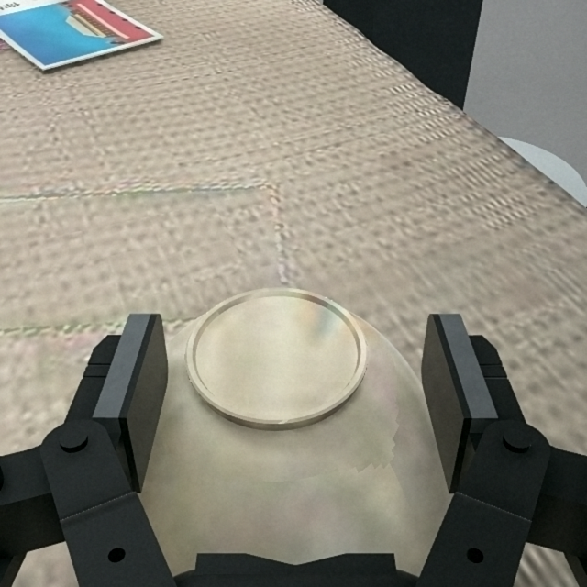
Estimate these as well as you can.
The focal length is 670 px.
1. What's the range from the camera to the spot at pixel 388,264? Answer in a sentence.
That's 299 millimetres.
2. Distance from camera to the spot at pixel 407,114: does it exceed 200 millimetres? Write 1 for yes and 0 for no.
1
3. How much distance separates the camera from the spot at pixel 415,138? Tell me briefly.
385 millimetres, roughly.
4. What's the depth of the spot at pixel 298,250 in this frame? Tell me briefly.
About 307 millimetres from the camera.
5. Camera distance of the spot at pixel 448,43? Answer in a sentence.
Its depth is about 796 millimetres.
